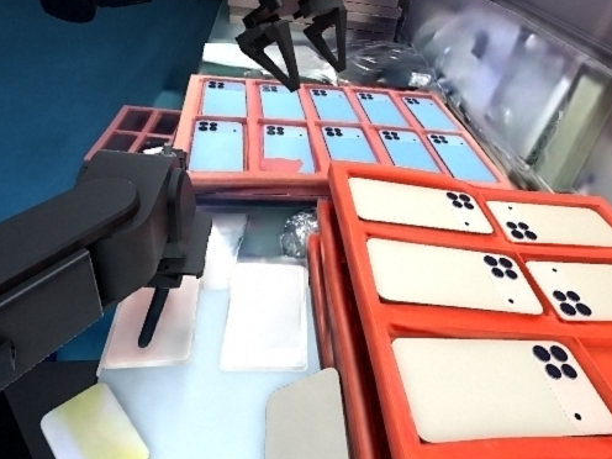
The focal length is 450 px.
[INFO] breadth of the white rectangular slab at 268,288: 7.0 centimeters.
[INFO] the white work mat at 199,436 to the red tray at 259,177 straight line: 33.9 centimeters.
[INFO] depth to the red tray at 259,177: 64.7 centimeters.
